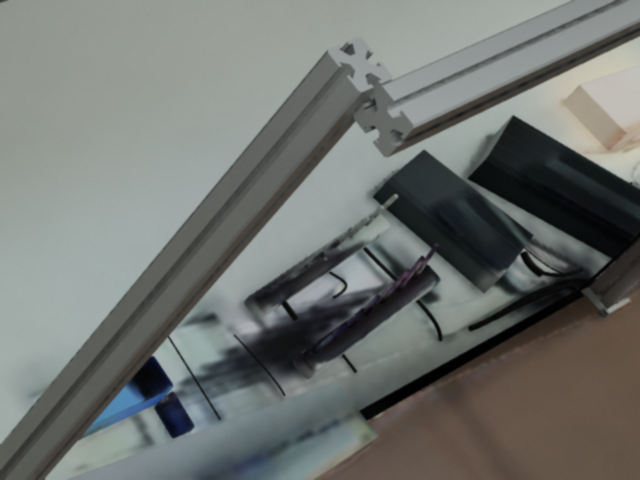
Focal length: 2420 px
Which is nearer to the camera, would you say: the power supply at (486, 234) or pixel (158, 386)?
It's pixel (158, 386).

If you measured straight from pixel (371, 220) to the power supply at (486, 234) with a ruler, what would you get?
I get 0.20 meters.

Tell me how far into the scene pixel (482, 253) sits, measured from the camera.
About 3.55 meters from the camera.

Find the depth of pixel (550, 389).
About 3.51 meters.

I'd like the distance from the camera to pixel (371, 220).
3.48 meters or so.

Between pixel (482, 253) and pixel (518, 142), what's the distance?
I get 0.25 meters.

So how far away from us is pixel (370, 319) in this picture?
Approximately 3.39 meters.

